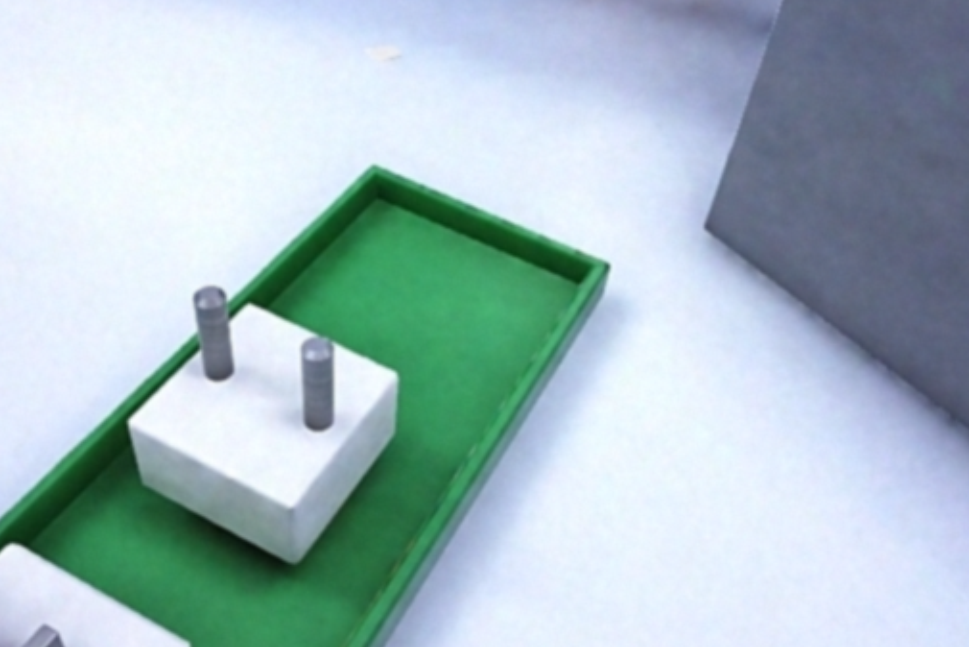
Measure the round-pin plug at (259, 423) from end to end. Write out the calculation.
Actual span ≈ 2.9 cm
Endpoints: (172, 378), (362, 477)
Apparent span = √((362 − 172)² + (477 − 378)²) = 214 px
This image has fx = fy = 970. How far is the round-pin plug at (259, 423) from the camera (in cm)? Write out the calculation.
Distance = focal length × actual span ÷ apparent span = 970 × 2.9 ÷ 214 = 13.1 cm
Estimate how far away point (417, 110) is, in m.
0.223
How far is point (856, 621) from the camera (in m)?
0.145
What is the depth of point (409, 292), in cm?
17.6
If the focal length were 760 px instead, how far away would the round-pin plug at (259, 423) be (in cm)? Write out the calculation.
Distance = focal length × actual span ÷ apparent span = 760 × 2.9 ÷ 214 = 10.3 cm
